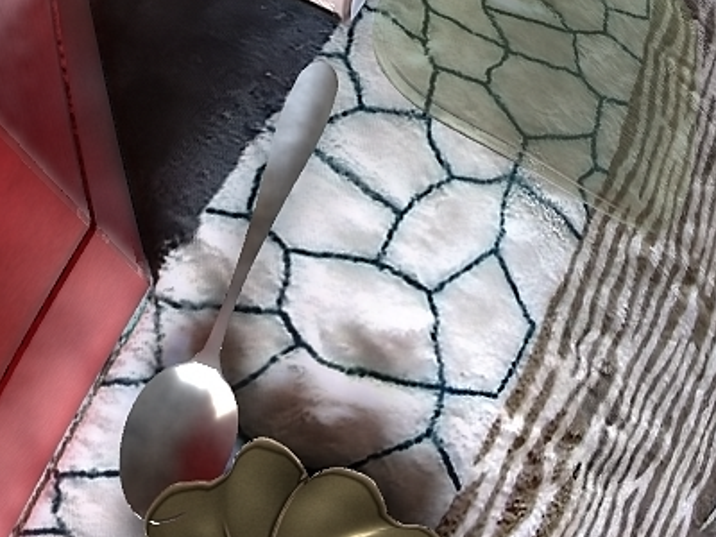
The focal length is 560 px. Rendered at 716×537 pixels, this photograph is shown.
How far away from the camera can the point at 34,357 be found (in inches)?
3.20

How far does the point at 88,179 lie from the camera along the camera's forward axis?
8.5 cm

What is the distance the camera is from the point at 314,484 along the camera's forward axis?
0.405 ft

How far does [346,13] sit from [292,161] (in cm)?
5.0

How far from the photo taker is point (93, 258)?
0.087 metres

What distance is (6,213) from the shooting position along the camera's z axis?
5.4 centimetres

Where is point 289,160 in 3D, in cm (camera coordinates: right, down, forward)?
(-1.7, -2.8, 14.2)

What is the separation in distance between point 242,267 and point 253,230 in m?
0.010

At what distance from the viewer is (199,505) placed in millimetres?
118

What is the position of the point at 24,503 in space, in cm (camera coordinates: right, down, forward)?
(-8.0, 5.9, 11.3)

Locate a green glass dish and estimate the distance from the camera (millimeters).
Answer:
[575, 76], 167 millimeters

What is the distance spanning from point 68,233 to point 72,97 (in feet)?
0.097

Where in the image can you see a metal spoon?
(187,400)

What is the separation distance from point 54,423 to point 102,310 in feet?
0.100

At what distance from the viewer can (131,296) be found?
121 millimetres

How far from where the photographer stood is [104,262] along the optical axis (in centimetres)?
9.3
